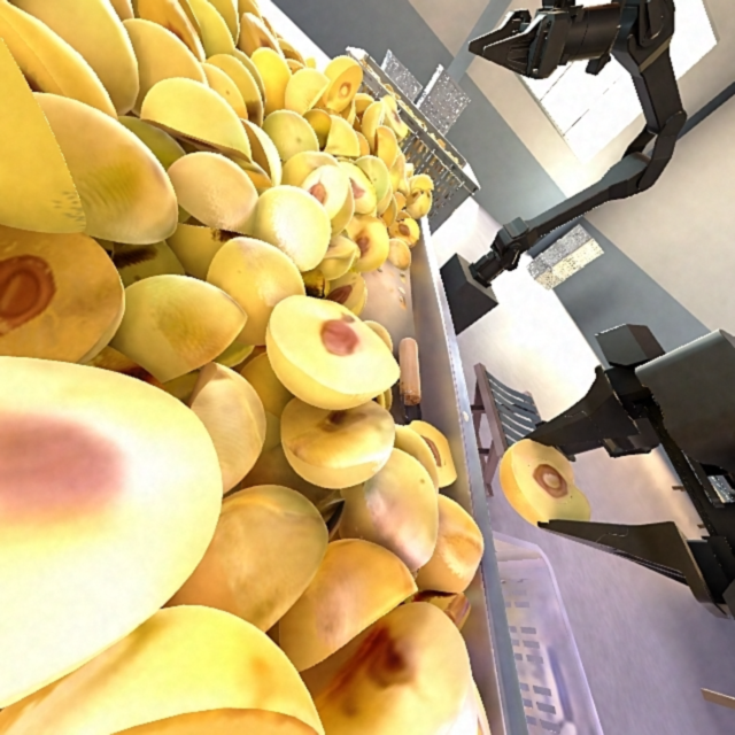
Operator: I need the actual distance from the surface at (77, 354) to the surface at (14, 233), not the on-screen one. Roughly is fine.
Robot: I'd say 5 cm.
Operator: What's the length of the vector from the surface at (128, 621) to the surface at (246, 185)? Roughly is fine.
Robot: approx 21 cm
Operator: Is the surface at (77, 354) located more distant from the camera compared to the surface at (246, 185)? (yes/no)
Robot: no
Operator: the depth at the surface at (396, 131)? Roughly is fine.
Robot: Roughly 49 cm from the viewpoint.
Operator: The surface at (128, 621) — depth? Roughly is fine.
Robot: Roughly 4 cm.
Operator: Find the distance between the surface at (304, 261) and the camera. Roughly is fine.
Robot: It's 20 cm away.
